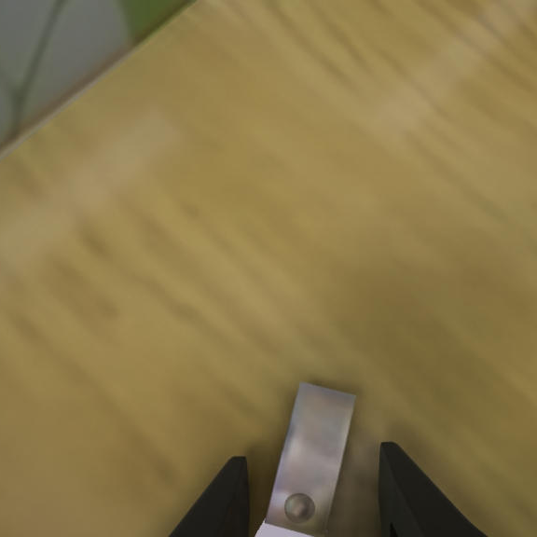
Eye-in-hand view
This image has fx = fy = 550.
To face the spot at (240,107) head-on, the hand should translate 1.9 cm to the left and 6.2 cm up.
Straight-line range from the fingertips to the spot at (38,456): 6.0 cm.
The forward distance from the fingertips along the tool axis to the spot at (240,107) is 7.4 cm.
